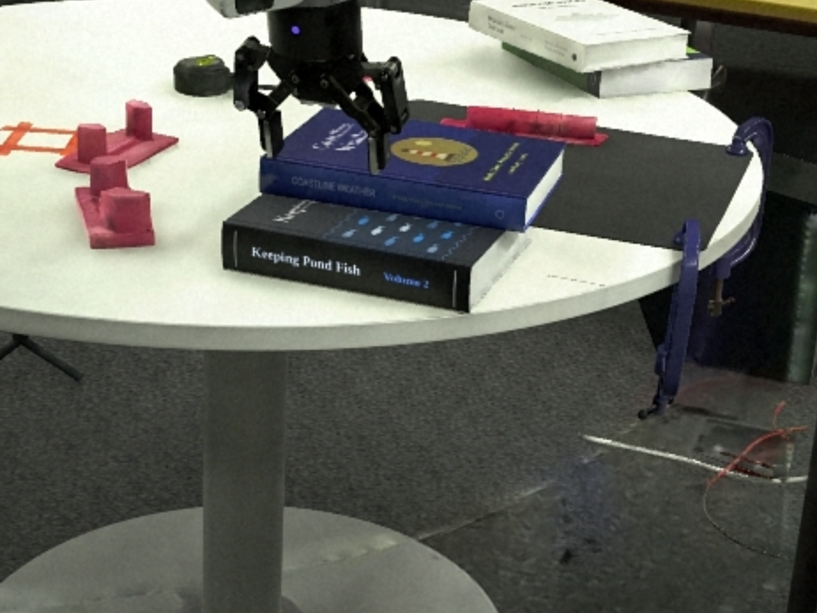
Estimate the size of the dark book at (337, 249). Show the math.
Real size ≈ 26.1 cm
Edges: (221, 233), (503, 273)
Size in pixels = √((503 - 221)² + (273 - 233)²) = 285 px
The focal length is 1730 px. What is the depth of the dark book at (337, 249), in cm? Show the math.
Distance from the camera = focal length × real size / size in pixels = 1730 × 26.1 / 285 = 158.4 cm
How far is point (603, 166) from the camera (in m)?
1.955
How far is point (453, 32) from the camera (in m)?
2.476
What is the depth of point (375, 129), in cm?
142.0
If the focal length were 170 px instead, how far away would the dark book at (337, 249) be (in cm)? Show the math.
Distance from the camera = focal length × real size / size in pixels = 170 × 26.1 / 285 = 15.6 cm
